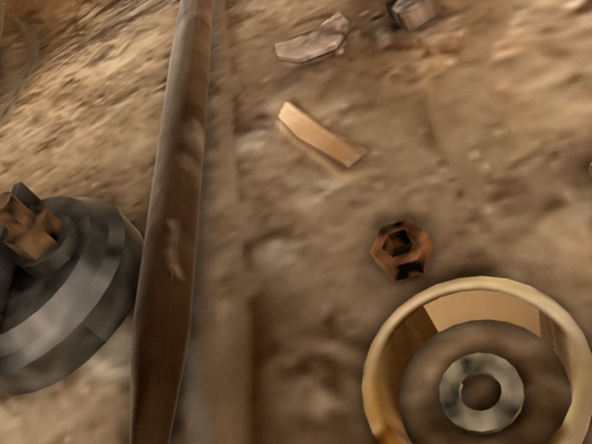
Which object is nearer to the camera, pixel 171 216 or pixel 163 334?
pixel 163 334

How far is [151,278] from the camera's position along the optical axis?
169 mm

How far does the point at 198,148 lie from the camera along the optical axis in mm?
212

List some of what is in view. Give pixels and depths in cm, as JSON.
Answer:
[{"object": "flat angular shard", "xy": [332, 35], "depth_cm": 23.7}, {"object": "copper coloured small nut", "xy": [387, 245], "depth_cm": 16.2}, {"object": "silver ring washer", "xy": [472, 419], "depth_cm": 12.9}, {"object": "cream-yellow ring", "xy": [404, 321], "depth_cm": 14.0}, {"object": "long metal bar", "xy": [170, 197], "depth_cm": 19.0}, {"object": "small light brown strip", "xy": [306, 124], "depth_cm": 20.8}]

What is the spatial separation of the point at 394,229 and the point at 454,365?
0.127 feet

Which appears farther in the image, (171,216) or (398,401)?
(171,216)

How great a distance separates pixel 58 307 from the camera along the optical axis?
0.174 metres

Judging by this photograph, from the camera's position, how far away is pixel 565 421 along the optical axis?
114mm

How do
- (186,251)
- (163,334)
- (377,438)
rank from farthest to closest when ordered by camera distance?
(186,251) → (163,334) → (377,438)

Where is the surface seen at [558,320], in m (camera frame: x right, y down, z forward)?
(0.051, 0.019, 0.125)

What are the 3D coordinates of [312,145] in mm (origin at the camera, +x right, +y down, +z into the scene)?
(5, -24, 200)

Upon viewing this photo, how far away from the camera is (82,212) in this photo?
7.60 inches

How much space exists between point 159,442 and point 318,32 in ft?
0.533

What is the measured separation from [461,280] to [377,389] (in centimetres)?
3.0

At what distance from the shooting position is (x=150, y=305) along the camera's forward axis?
0.163 m

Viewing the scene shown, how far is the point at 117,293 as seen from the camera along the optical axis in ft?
0.597

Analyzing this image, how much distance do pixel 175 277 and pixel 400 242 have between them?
6.0 centimetres

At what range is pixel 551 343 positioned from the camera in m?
0.132
